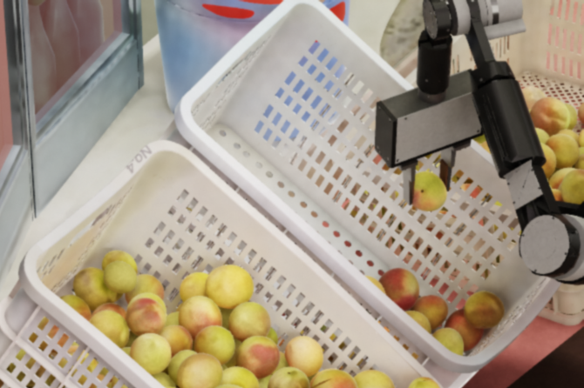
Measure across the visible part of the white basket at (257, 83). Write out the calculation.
True size ≈ 53.4 cm
Edges: (224, 56), (526, 327)
Apparent size = sqrt((526 - 224)^2 + (327 - 56)^2) = 406 px
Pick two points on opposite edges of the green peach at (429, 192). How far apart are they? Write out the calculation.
True size ≈ 5.2 cm
Edges: (427, 211), (432, 173)
Apparent size = sqrt((432 - 427)^2 + (211 - 173)^2) = 38 px
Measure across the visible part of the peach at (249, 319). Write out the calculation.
True size ≈ 5.5 cm
Edges: (228, 325), (270, 315)
Apparent size = sqrt((270 - 228)^2 + (325 - 315)^2) = 43 px
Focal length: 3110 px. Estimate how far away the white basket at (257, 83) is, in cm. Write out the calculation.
Distance from the camera = focal length * true size / apparent size = 3110 * 53.4 / 406 = 409.0 cm
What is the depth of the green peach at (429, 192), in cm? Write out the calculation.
Distance from the camera = focal length * true size / apparent size = 3110 * 5.2 / 38 = 425.6 cm
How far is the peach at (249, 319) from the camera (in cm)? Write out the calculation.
Distance from the camera = focal length * true size / apparent size = 3110 * 5.5 / 43 = 397.8 cm
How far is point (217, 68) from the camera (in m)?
4.068
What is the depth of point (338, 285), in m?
3.969
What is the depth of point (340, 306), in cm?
396.9
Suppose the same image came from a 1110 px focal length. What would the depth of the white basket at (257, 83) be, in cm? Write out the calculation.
Distance from the camera = focal length * true size / apparent size = 1110 * 53.4 / 406 = 146.0 cm
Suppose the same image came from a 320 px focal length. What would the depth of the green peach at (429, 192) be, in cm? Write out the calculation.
Distance from the camera = focal length * true size / apparent size = 320 * 5.2 / 38 = 43.8 cm
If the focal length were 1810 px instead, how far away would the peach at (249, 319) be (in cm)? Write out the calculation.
Distance from the camera = focal length * true size / apparent size = 1810 * 5.5 / 43 = 231.5 cm
